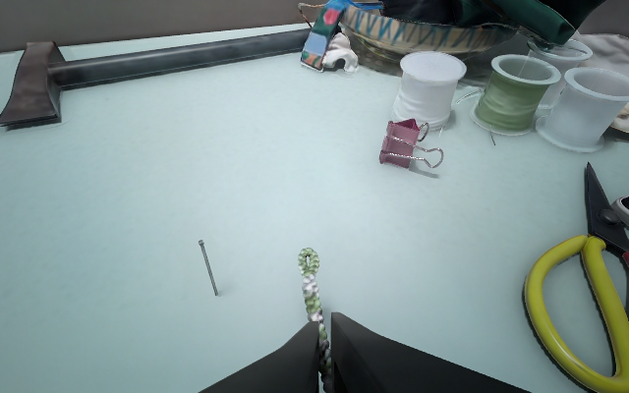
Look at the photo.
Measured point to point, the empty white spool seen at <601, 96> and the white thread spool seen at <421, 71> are 120 millimeters apart.
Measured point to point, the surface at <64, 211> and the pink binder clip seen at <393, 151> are 219 millimeters apart.
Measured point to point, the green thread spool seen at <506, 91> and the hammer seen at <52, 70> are 384 millimeters apart.
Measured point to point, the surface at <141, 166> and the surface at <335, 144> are 144 millimeters apart.
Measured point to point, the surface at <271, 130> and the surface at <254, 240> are 109 millimeters apart.
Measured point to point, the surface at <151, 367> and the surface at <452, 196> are 195 millimeters apart.
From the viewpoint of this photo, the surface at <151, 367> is 142 millimeters away.
